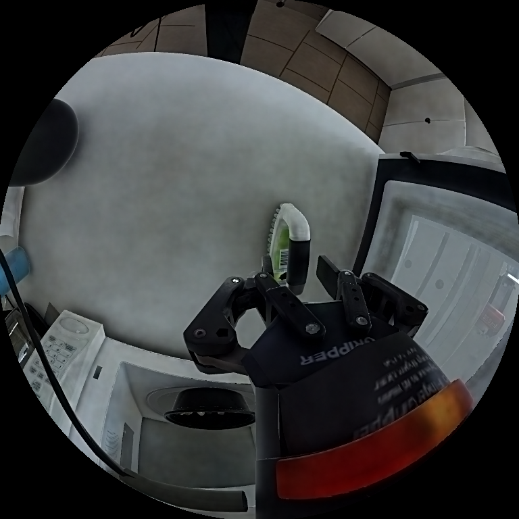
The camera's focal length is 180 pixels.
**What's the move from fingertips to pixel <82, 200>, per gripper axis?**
263mm left, 83mm up and 17mm forward

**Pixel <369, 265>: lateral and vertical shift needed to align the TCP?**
119mm right and 25mm down

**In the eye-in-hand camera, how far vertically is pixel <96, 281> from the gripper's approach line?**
37mm down

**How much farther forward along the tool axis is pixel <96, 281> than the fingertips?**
14mm

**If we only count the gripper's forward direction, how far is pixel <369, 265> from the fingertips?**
38mm

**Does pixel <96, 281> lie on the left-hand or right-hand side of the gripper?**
left

